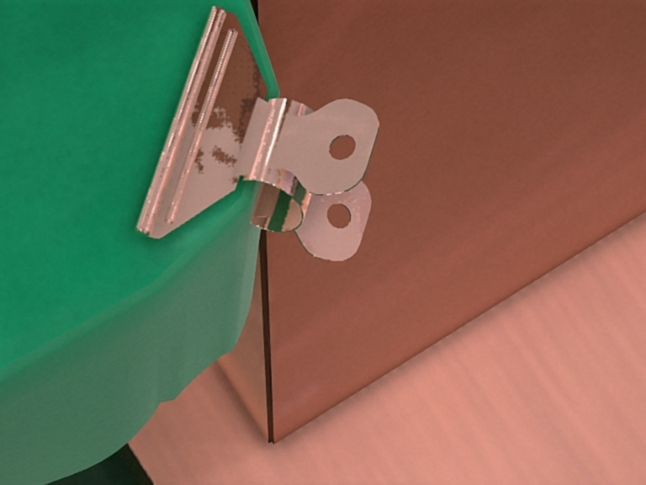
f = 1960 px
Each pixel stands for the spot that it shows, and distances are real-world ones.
the spot at (166, 478) → the spot at (412, 221) length = 27.6 cm.
the spot at (619, 304) / the bulldog clip at pixel (260, 143) distance = 59.4 cm.
depth of the spot at (436, 306) = 103.4 cm.
the spot at (412, 221) distance from viewpoint = 87.5 cm.
